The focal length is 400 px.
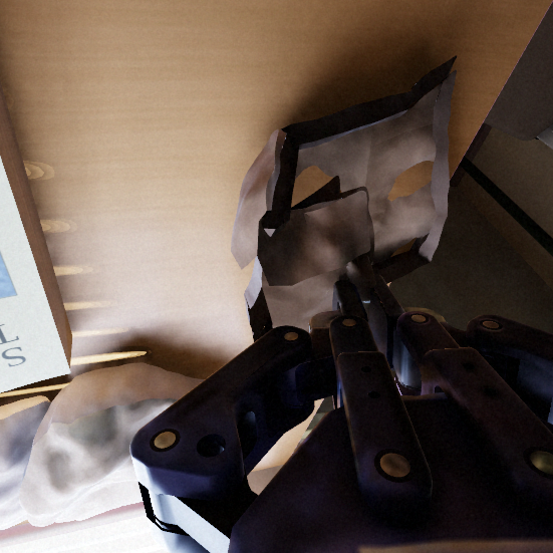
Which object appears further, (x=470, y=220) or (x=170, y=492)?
(x=470, y=220)

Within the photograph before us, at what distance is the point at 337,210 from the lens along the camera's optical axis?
137 millimetres

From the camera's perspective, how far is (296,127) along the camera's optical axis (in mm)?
143

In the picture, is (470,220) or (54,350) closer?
(54,350)

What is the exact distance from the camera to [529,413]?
0.08 m

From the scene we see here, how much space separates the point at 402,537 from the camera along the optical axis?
0.07 meters

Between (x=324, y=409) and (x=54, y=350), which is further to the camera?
(x=324, y=409)

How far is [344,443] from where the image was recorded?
0.08 meters

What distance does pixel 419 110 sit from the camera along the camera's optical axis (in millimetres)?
169

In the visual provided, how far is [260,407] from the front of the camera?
106 mm

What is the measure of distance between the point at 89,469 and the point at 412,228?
0.737 ft

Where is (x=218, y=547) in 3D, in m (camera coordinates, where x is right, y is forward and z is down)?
(-0.011, 0.077, 0.051)

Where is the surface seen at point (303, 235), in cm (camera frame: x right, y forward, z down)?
(0.9, 13.8, -1.4)

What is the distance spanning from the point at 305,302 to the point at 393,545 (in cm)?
10.2

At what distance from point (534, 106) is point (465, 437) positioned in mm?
572

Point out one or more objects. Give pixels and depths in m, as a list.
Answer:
- long dark rod [543,239]: 0.688 m

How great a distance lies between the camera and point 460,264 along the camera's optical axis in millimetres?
926

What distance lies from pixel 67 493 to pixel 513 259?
1.02 meters
